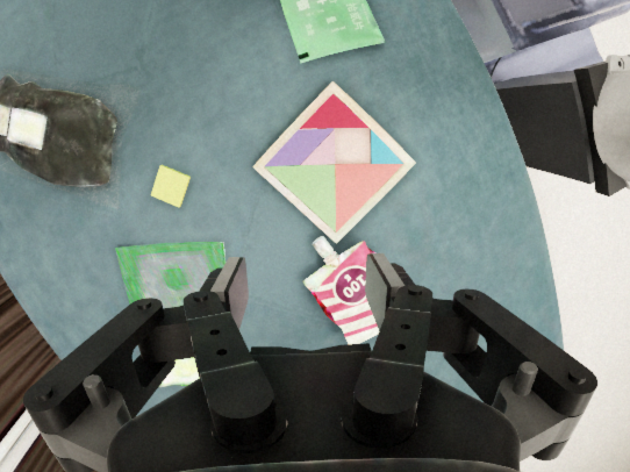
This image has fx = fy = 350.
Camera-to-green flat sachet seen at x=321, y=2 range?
29.2 cm
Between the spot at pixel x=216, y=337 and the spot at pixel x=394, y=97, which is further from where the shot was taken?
the spot at pixel x=394, y=97
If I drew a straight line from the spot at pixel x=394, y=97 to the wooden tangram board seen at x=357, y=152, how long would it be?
7.1 cm
